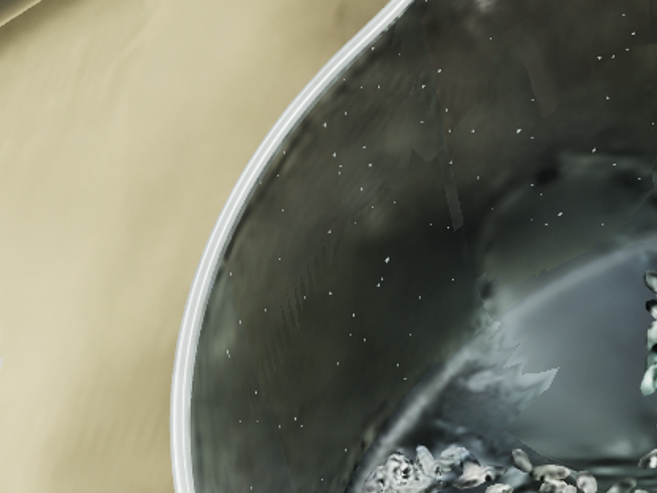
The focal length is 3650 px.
Prompt: What's the distance to the point at x=389, y=331 from the camera position? Measure in centimetres. Format: JSON
Response: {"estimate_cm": 53.2}

Prompt: What's the distance to the point at x=504, y=392 from the camera position? Measure in centimetres. Format: JSON
Response: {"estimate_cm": 54.2}

Prompt: What's the distance to the point at x=308, y=399 from the camera position? Measure in centimetres. Format: JSON
Response: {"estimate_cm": 51.5}

Prompt: What's the distance to the point at x=569, y=307 from the camera position? Measure in centimetres. Format: JSON
Response: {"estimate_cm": 54.8}

Prompt: What's the distance to the point at x=522, y=177 from the camera position? Measure in centimetres. Format: JSON
Response: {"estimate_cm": 53.1}

Prompt: What's the distance to the point at x=648, y=221 from the camera position? Measure in centimetres. Format: JSON
Response: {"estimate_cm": 55.1}

